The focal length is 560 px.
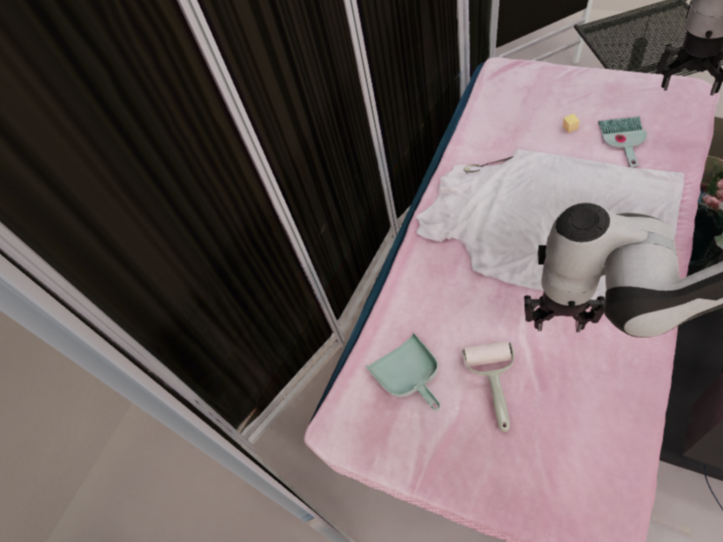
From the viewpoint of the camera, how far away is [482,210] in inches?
60.13

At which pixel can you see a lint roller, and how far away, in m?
[484,352], 1.262 m

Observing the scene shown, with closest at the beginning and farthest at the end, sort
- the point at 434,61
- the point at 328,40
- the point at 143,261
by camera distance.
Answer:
the point at 143,261, the point at 328,40, the point at 434,61

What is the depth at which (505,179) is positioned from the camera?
5.140 ft

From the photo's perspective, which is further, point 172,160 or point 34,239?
point 172,160

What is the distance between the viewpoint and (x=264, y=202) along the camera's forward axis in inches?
56.24

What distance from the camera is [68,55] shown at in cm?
90.9

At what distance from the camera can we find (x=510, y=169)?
1.583m

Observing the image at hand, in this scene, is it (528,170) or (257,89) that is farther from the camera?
(528,170)

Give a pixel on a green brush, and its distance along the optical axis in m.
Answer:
(620, 129), 1.591 m

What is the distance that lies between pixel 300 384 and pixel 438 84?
3.935 ft

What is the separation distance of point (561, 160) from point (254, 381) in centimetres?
115.2

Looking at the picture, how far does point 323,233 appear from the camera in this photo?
1.767 m

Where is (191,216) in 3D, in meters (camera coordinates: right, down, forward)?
(-0.388, -0.125, 1.273)

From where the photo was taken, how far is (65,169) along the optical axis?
3.276 ft

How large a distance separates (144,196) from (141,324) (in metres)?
0.340

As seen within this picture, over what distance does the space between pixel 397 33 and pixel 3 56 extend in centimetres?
115.2

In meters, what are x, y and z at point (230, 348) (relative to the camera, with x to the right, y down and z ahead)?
(-0.381, 0.226, 1.626)

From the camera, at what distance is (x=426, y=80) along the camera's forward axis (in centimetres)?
196.4

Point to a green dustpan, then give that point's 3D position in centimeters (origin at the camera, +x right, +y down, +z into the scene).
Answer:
(404, 364), at (10.1, 22.2, 132.7)
